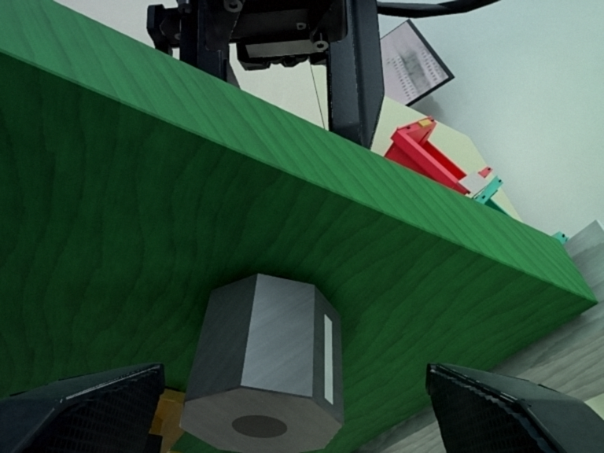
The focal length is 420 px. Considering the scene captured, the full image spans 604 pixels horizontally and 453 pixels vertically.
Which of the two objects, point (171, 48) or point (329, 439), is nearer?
point (329, 439)

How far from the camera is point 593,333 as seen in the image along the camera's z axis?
0.308ft

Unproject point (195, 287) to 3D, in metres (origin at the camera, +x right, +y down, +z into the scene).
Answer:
(-0.023, 0.013, 0.089)

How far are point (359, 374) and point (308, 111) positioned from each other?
1.722ft

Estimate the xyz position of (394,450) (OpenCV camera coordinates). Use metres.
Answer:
(0.031, 0.075, 0.141)

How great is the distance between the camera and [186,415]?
0.073 meters

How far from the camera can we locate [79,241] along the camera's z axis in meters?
0.079

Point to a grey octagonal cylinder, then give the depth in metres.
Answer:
[245,355], 0.069 metres

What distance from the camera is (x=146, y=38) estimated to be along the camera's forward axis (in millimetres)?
516

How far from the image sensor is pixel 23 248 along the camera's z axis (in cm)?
8.1

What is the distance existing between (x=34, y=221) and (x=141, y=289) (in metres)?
0.024

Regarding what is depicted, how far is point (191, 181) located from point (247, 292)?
0.078ft

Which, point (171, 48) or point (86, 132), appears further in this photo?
point (171, 48)

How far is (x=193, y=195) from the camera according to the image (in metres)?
0.072

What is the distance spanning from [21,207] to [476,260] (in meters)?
0.085

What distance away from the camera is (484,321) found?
98mm

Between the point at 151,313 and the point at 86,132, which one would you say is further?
the point at 151,313

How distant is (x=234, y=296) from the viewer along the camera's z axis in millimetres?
81
